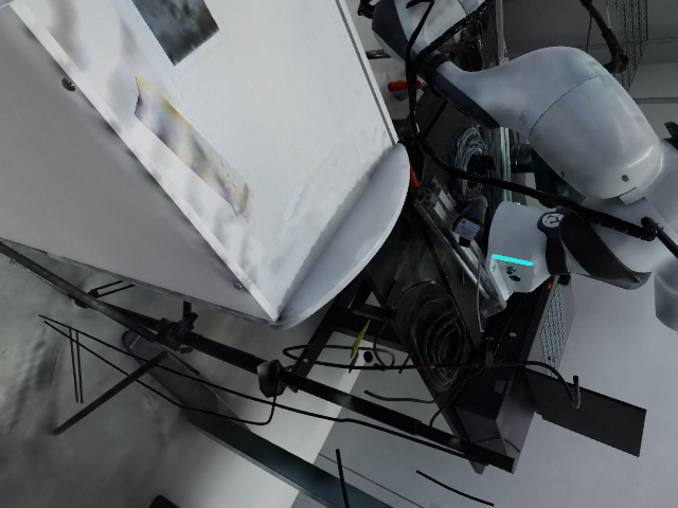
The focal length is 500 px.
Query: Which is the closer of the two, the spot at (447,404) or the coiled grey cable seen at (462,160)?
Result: coiled grey cable seen at (462,160)
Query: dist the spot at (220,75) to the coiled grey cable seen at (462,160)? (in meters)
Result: 0.634
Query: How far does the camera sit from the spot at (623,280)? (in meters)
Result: 1.454
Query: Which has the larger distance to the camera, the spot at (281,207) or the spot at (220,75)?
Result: spot at (281,207)
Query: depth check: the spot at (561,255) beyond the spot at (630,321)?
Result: nope
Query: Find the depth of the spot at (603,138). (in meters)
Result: 0.514
